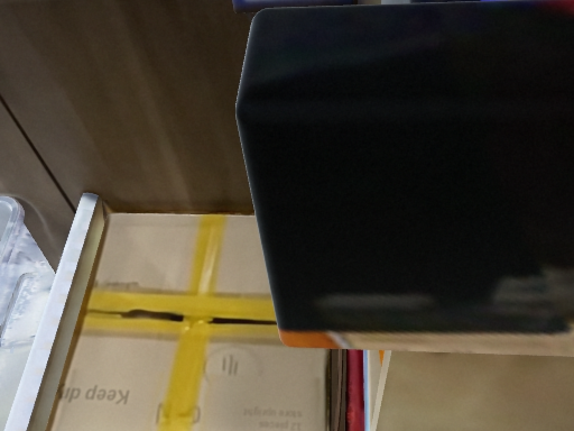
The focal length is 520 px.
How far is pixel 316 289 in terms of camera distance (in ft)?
0.65

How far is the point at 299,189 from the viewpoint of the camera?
0.502ft

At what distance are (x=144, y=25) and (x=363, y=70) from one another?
564mm

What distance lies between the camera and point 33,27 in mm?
643

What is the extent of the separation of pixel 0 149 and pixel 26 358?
368 mm

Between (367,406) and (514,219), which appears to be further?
(367,406)

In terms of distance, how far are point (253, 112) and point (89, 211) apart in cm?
80.9

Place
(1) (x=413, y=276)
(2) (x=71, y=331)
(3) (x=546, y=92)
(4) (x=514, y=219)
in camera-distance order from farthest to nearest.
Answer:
(2) (x=71, y=331) > (1) (x=413, y=276) > (4) (x=514, y=219) > (3) (x=546, y=92)

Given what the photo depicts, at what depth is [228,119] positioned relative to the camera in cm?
74.2

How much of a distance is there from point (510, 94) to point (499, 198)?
3.5cm

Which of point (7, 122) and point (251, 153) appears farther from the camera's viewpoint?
point (7, 122)

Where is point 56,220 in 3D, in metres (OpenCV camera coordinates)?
(-0.429, 0.009, 0.970)

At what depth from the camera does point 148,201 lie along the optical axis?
0.91m

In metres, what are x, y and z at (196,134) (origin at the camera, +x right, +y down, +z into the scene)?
(-0.133, -0.120, 0.769)

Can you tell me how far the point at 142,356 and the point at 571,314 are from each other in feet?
2.06

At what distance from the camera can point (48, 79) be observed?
0.71 metres

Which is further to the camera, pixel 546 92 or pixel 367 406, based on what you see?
pixel 367 406

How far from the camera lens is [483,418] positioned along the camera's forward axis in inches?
13.75

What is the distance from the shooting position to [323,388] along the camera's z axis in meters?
0.68

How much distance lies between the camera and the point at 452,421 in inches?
14.12

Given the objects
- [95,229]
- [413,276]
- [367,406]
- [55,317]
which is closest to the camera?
[413,276]

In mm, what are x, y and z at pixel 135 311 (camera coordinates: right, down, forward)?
(-224, 141, 768)

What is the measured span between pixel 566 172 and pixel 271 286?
11.0 centimetres
